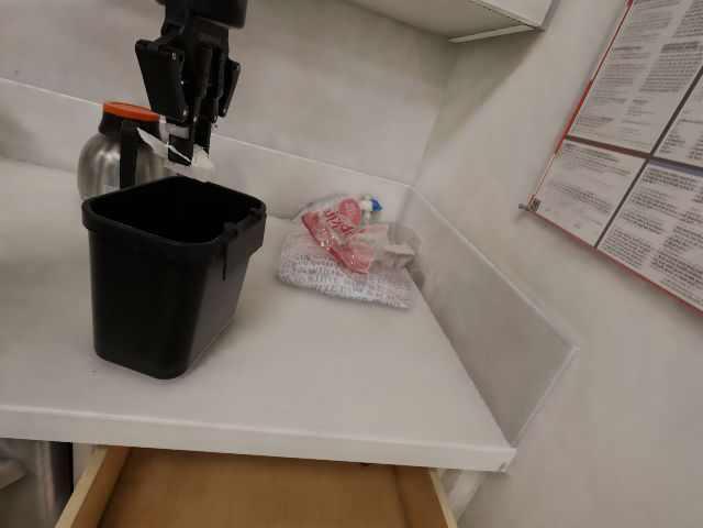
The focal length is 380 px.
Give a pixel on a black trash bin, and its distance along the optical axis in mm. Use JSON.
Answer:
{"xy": [156, 251], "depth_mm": 324}

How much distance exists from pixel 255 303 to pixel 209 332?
0.456ft

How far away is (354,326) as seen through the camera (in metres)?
0.593

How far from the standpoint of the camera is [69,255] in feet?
1.794

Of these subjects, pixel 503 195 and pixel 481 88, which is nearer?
pixel 503 195

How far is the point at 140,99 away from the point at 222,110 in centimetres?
53.4

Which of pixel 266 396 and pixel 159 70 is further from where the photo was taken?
pixel 266 396

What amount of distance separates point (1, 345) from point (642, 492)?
599mm

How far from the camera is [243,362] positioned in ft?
1.492

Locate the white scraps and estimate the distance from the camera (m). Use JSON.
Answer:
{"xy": [207, 169], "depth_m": 0.383}

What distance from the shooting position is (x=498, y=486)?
472mm

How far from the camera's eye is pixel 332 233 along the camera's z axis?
700mm

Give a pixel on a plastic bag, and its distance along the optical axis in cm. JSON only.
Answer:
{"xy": [368, 250], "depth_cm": 66.4}

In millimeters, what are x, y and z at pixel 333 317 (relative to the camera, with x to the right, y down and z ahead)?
(-28, 83, 599)

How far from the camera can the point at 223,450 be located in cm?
38.5

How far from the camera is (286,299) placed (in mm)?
605

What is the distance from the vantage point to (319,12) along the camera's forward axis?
0.768 metres

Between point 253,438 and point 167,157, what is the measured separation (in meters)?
0.291

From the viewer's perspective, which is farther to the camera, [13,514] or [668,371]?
[13,514]

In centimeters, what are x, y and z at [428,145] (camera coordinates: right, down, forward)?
(18.2, -27.8, 90.0)
